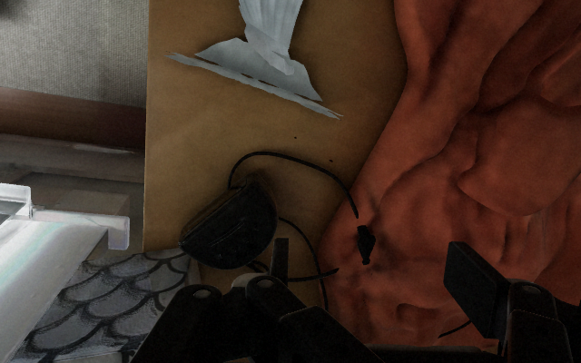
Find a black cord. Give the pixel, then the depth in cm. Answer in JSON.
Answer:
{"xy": [230, 180], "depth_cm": 35.5}

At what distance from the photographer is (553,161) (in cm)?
27.7

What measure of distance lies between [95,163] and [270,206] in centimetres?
82.9

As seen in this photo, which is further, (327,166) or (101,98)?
(101,98)

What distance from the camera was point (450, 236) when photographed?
13.24 inches

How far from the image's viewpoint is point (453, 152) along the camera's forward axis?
12.50 inches

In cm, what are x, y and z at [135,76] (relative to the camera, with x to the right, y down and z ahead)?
(-43.4, -29.4, 101.9)

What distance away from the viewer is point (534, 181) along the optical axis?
0.274 meters

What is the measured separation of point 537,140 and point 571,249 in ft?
0.632

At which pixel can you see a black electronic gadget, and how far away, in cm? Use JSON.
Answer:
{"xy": [207, 234], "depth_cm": 32.9}

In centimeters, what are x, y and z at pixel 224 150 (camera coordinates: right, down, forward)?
(-6.3, -3.0, 35.0)

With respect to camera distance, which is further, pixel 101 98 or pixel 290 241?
pixel 101 98

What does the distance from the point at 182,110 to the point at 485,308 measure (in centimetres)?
28.6

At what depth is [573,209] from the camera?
16.54 inches

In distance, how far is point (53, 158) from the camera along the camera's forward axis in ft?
3.180

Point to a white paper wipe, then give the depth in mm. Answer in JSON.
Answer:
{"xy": [272, 48], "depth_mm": 296}

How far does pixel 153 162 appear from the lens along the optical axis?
346 millimetres

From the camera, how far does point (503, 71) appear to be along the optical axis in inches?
13.15

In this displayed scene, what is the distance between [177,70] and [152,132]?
61mm

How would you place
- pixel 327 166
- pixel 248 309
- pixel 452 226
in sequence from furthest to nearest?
1. pixel 327 166
2. pixel 452 226
3. pixel 248 309
